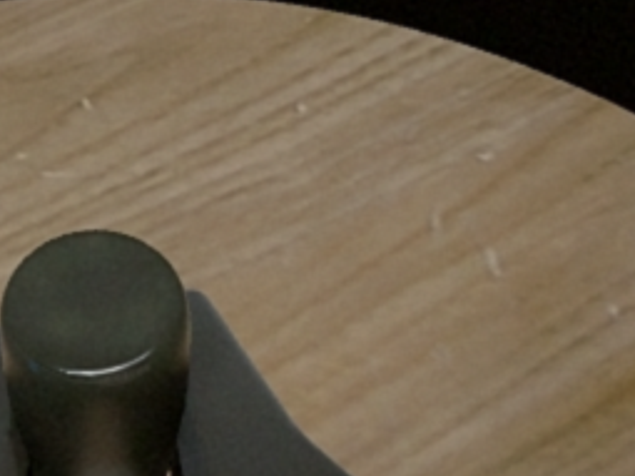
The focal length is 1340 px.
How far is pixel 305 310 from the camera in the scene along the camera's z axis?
299 mm

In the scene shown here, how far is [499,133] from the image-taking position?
33.4 cm

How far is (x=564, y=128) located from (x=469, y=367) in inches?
2.90

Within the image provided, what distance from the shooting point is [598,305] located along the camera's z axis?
1.013ft

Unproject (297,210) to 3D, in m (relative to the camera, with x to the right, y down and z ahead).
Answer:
(-0.005, -0.006, 0.314)

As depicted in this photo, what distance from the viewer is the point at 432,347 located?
0.298m

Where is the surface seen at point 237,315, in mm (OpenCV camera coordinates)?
(-18, 17, 296)

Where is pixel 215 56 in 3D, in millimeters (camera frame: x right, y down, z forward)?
(-26, -46, 339)

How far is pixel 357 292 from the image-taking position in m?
0.303

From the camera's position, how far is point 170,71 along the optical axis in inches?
13.18

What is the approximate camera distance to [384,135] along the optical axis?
0.330 metres

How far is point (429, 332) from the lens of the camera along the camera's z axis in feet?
0.983

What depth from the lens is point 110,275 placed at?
0.318 feet
